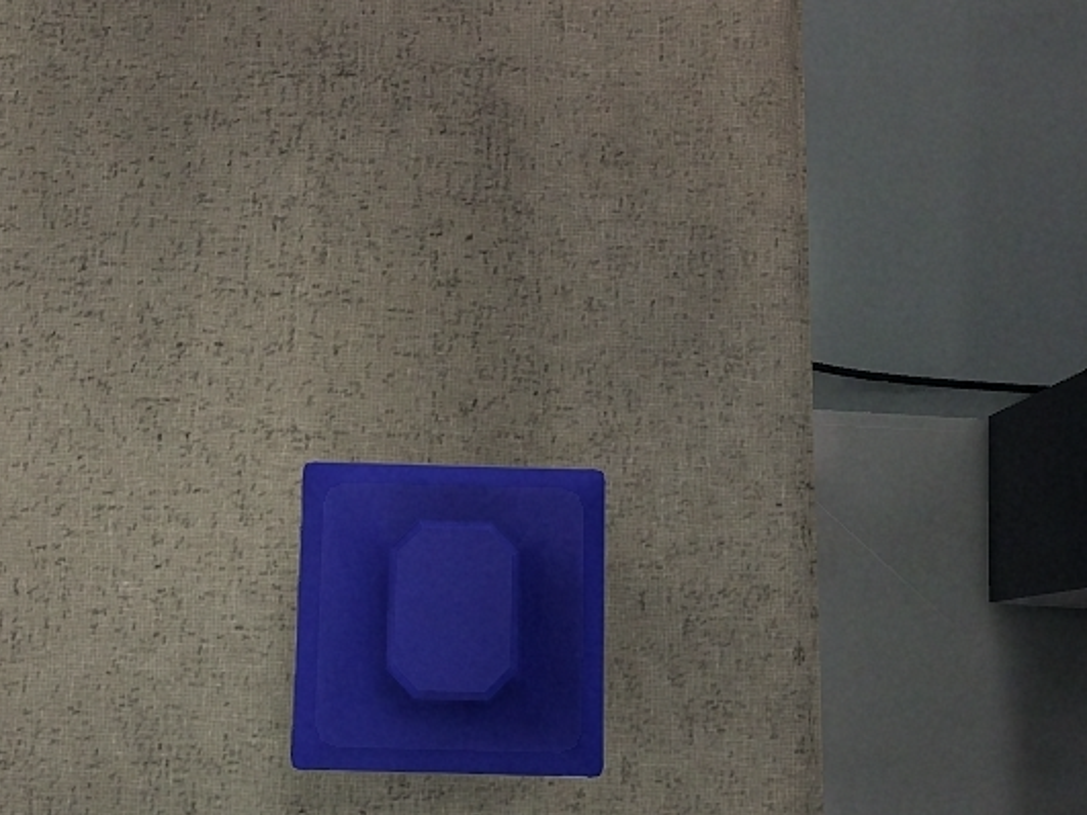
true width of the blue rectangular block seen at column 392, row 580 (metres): 0.044
